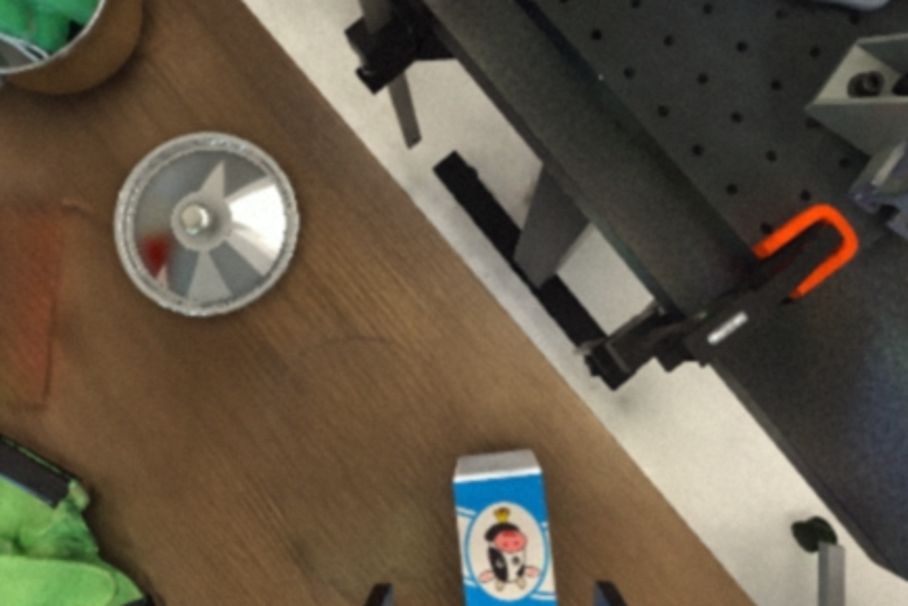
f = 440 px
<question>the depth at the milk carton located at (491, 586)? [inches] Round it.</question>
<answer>7 in.</answer>
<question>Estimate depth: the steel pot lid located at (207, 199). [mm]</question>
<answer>227 mm.</answer>
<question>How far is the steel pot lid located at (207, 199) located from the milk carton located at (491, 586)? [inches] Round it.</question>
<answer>9 in.</answer>
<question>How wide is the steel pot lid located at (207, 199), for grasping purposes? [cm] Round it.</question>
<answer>10 cm.</answer>
